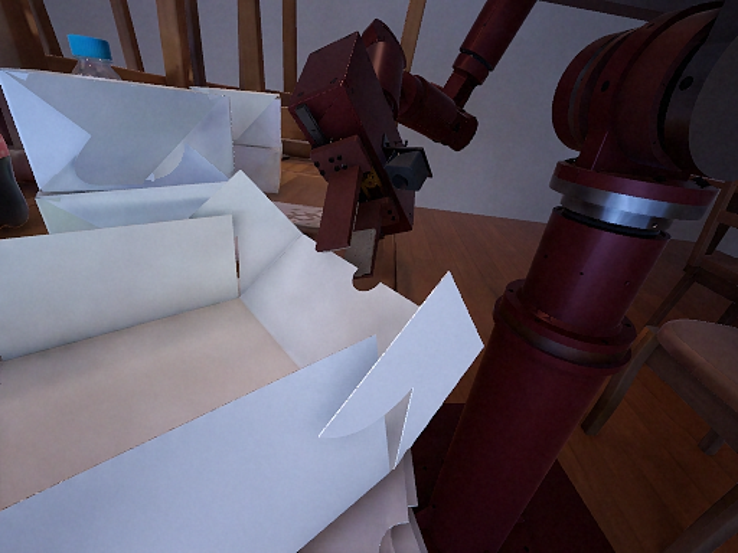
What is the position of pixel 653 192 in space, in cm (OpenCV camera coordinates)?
(22.1, -6.5, 24.9)

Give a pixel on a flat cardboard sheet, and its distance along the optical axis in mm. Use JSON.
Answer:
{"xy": [412, 501], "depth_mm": 130}

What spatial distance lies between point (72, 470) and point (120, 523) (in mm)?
76

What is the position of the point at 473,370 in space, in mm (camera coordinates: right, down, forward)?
(427, 385, 1313)

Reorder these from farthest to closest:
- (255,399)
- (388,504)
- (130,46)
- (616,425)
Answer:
(616,425), (130,46), (388,504), (255,399)

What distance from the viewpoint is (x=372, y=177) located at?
0.805 feet

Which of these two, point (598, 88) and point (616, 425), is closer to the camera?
point (598, 88)

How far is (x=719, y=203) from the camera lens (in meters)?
1.398

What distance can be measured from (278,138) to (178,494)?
501mm

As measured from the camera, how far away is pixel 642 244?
0.278 meters

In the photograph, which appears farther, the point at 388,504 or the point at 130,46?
the point at 130,46

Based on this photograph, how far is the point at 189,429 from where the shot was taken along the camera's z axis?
81 mm

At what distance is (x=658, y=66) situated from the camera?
0.741 feet

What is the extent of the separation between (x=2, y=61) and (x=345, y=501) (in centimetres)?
58.0

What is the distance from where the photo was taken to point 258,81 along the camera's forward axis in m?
0.796

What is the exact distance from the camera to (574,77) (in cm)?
30.4

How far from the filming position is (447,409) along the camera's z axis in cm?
83.3

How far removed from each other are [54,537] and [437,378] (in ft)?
0.358
